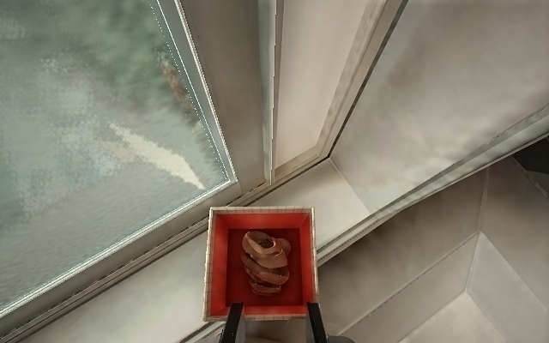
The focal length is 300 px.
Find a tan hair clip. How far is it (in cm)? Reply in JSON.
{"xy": [268, 249], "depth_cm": 22.7}
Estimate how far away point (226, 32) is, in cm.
10.4
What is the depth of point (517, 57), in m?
0.107
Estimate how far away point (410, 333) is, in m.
0.480
